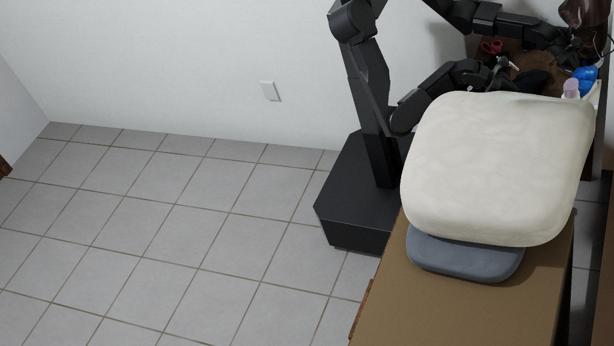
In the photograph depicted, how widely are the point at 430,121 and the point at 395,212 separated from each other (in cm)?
97.3

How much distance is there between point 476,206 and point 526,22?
916mm

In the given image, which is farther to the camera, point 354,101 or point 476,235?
point 354,101

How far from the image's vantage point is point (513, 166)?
5.625ft

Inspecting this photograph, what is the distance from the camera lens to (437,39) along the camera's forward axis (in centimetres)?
275.3

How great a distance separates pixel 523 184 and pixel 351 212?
1298 mm

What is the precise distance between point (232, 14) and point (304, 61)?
1.352 feet

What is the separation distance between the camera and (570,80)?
2048 millimetres

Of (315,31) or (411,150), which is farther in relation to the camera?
(315,31)

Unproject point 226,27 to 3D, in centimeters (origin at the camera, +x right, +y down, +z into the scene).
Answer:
(-39.9, -71.9, 317.9)

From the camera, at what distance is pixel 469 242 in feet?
5.868

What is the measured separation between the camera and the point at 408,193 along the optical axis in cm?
178.5

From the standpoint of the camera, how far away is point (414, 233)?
1.862 m

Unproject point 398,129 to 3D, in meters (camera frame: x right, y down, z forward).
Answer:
(0.300, -0.142, 2.105)

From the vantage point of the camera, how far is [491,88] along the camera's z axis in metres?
2.121

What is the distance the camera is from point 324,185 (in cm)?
306.8

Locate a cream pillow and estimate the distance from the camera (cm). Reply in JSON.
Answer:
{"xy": [457, 166], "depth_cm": 176.7}
